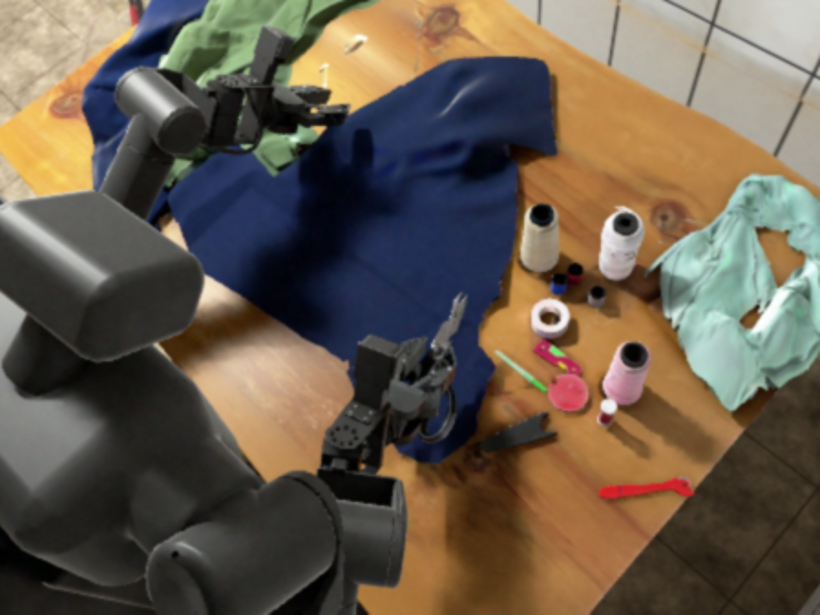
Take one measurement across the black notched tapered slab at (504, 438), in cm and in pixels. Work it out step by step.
Physical size ≈ 8.6 cm
Edges: (480, 447), (540, 427)
Size in the image = √((540 - 480)² + (447 - 427)²) = 63 px
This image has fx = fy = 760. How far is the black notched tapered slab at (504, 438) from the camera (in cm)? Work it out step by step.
Depth = focal length × physical size / size in the image = 760 × 8.6 / 63 = 103.7 cm
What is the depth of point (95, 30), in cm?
280.9
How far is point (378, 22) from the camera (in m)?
1.45
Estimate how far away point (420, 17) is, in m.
1.44
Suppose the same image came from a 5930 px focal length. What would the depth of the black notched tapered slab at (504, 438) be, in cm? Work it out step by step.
Depth = focal length × physical size / size in the image = 5930 × 8.6 / 63 = 809.5 cm
